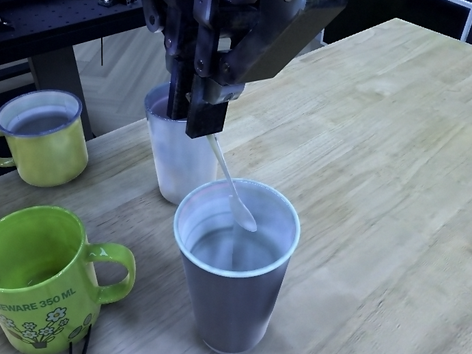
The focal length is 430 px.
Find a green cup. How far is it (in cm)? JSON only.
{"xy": [33, 265], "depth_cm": 41.1}
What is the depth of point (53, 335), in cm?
35.4
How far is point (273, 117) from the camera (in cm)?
66.1
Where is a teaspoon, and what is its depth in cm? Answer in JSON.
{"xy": [239, 212], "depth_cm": 32.1}
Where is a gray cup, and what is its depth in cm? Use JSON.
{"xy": [230, 262], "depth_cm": 39.8}
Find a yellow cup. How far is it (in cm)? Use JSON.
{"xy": [26, 127], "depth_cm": 55.2}
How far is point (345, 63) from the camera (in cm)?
81.2
